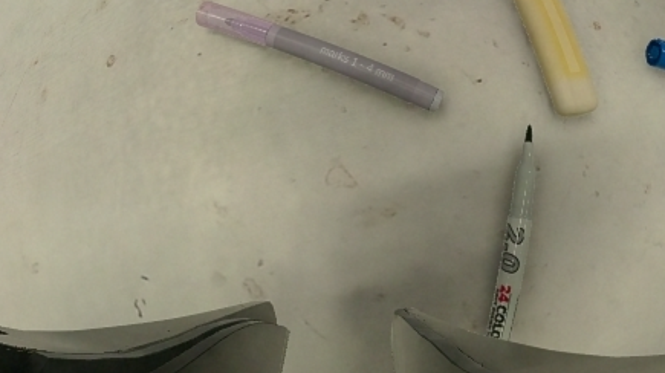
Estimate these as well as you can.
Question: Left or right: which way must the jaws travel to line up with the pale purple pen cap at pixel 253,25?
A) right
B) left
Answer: B

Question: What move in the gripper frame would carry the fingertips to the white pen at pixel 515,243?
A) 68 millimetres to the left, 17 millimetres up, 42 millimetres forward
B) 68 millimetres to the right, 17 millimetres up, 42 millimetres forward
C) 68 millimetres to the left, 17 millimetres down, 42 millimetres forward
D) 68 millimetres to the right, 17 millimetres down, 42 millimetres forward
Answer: D

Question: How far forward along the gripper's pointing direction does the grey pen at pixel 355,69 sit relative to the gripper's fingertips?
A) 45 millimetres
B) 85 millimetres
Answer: B

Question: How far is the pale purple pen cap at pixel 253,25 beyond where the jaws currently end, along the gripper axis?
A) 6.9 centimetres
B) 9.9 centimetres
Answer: B

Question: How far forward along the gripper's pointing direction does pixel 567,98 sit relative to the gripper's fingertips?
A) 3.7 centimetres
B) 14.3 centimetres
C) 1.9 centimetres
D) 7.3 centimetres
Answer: D

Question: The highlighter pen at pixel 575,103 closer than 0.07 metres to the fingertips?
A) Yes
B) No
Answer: B

